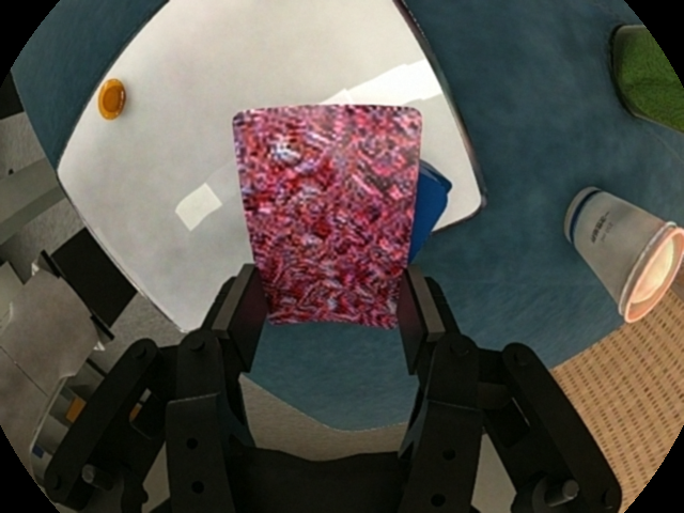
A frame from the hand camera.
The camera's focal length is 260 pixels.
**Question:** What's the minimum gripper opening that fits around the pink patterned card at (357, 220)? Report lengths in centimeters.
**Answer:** 6 cm.

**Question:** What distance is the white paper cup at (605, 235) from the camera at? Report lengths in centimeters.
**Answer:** 11 cm.

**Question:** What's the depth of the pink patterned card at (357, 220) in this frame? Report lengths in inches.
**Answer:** 3 in.

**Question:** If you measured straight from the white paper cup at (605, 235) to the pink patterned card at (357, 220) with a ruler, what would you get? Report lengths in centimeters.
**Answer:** 17 cm.

